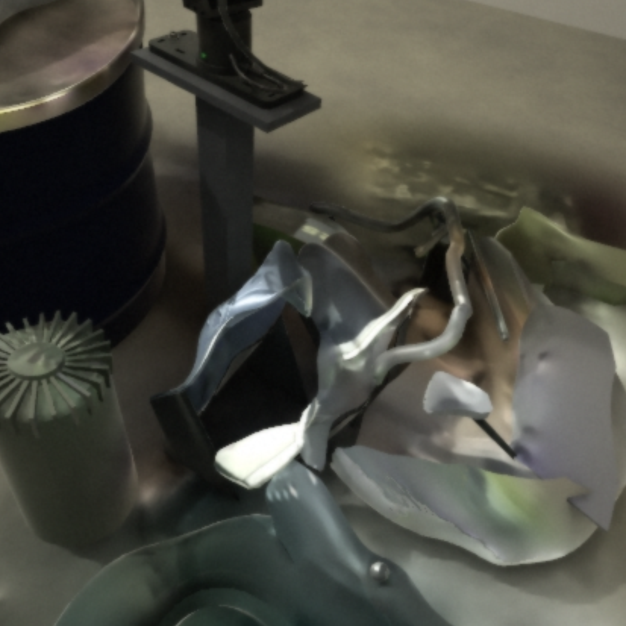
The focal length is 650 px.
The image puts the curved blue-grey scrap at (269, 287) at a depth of 82.1 cm.
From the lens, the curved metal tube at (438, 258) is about 113.0 cm away.
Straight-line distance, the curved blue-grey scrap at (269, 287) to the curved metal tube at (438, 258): 41.9 cm.
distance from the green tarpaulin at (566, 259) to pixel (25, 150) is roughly 90.4 cm
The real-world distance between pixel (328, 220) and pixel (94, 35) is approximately 47.7 cm.
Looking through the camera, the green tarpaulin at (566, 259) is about 118.6 cm away.
